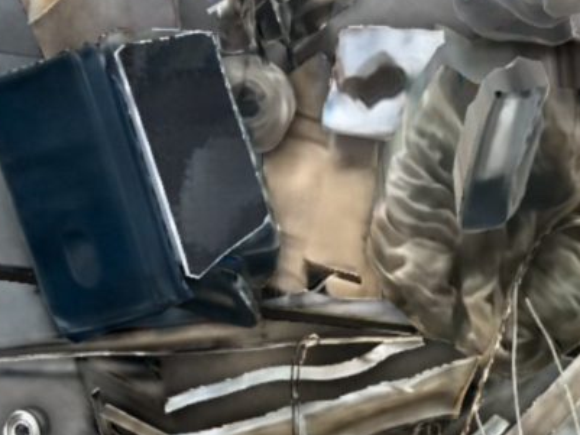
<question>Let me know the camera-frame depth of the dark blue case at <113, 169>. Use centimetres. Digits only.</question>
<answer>85.4</answer>
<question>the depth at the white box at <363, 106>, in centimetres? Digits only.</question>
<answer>88.7</answer>
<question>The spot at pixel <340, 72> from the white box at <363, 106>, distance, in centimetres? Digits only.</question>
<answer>2.7</answer>
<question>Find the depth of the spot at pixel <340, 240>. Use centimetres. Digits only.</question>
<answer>89.8</answer>
